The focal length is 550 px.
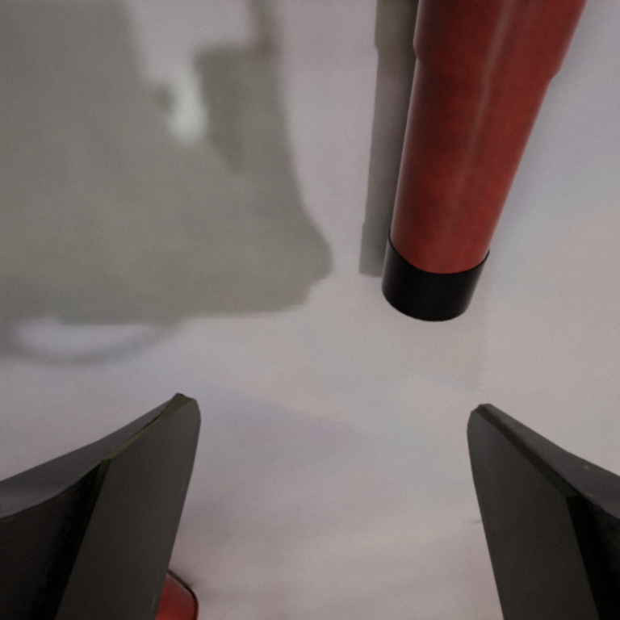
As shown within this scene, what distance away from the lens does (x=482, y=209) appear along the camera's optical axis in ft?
0.54

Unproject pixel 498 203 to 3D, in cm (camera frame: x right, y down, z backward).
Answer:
(5.8, -3.3, -16.7)

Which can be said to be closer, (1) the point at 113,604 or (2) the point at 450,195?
(1) the point at 113,604

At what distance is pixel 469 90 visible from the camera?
14.0 cm

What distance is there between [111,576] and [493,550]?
0.08 meters

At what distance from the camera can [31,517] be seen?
0.07 metres

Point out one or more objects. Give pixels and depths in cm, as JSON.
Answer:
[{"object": "red leg", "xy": [456, 161], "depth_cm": 15.4}]

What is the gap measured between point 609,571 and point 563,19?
0.385 ft

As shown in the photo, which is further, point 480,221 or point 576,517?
point 480,221

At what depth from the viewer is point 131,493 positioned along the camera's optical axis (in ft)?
0.34

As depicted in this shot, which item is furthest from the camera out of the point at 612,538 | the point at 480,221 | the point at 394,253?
the point at 394,253

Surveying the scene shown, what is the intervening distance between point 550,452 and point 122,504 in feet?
0.26

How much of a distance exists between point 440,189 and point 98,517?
124 millimetres

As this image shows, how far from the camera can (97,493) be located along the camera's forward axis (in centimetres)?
9.0

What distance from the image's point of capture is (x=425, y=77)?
148 millimetres

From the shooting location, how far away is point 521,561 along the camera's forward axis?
0.11m

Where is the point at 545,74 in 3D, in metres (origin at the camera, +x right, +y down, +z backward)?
(0.059, -0.059, -0.137)

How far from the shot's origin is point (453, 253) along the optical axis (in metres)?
0.18
